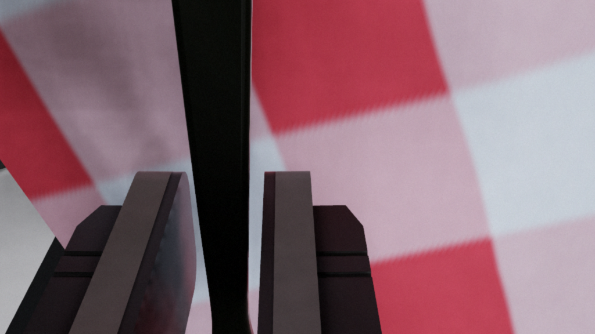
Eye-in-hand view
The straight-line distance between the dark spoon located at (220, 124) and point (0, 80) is 7.7 cm.
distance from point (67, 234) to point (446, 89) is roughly 9.7 cm
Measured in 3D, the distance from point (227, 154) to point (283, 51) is 5.4 cm.
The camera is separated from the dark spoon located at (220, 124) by 8.6 cm.
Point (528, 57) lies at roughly 13.7 cm from the camera.
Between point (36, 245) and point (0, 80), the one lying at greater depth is point (36, 245).
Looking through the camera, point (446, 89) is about 14.1 cm away.
